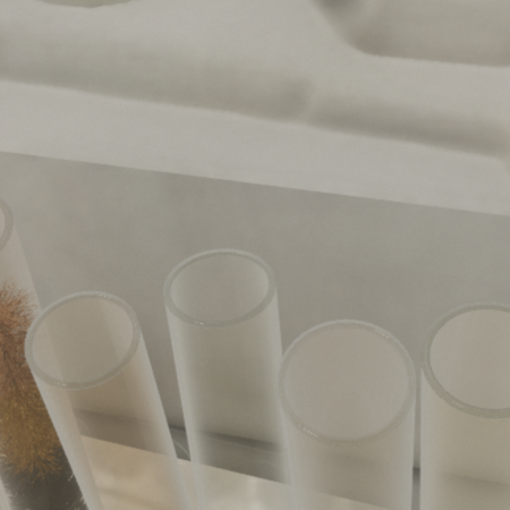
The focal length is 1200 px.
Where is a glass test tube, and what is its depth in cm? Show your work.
Location: (104, 447)
Edges: (53, 423), (158, 393)
Size in the image = sqrt((158 - 53)^2 + (423 - 393)^2) = 109 px
Real size: about 3.0 cm
Depth = focal length * real size / size in the image = 1200 * 3.0 / 109 = 33.0 cm
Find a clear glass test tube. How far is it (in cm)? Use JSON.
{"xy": [496, 417], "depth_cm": 25.7}
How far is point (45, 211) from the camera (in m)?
0.383
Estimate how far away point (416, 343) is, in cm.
38.8
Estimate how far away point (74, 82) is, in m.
0.399
